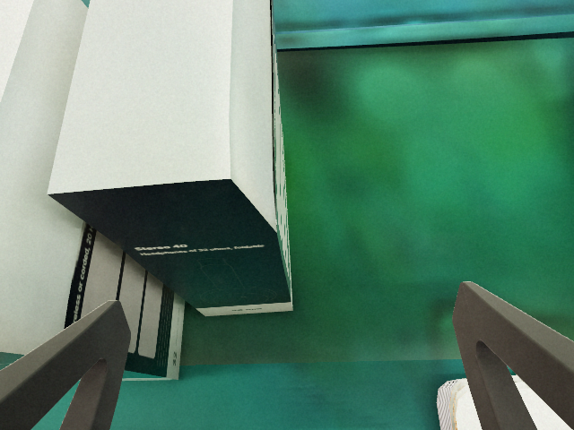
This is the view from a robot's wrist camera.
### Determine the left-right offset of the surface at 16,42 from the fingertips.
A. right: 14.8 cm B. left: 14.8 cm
B

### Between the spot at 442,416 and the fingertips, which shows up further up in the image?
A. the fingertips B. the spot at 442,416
A

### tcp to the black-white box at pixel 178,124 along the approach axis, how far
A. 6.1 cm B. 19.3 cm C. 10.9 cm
C

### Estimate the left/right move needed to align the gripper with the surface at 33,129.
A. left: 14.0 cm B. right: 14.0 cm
A

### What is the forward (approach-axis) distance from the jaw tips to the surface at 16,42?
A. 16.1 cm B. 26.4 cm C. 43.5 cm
A

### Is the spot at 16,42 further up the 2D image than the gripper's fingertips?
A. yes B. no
A

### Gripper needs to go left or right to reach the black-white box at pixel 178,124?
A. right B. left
B

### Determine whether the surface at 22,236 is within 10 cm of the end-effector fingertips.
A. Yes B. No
B

